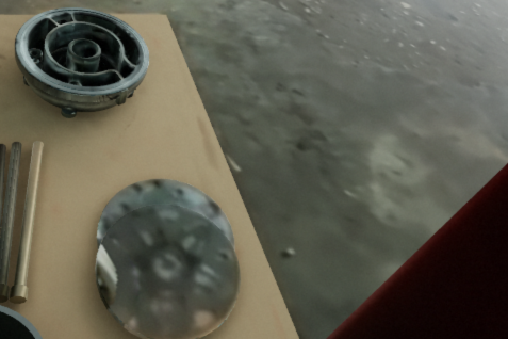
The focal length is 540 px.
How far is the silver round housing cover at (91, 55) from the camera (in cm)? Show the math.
True span ≈ 10.8 cm
Edge pixels: (22, 73), (145, 43)
Span in pixels = √((145 - 22)² + (73 - 43)²) = 127 px
Depth = focal length · true span / span in pixels = 540 · 10.8 / 127 = 45.9 cm
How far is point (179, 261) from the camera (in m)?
0.36
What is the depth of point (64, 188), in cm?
38.6
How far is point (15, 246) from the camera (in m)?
0.35
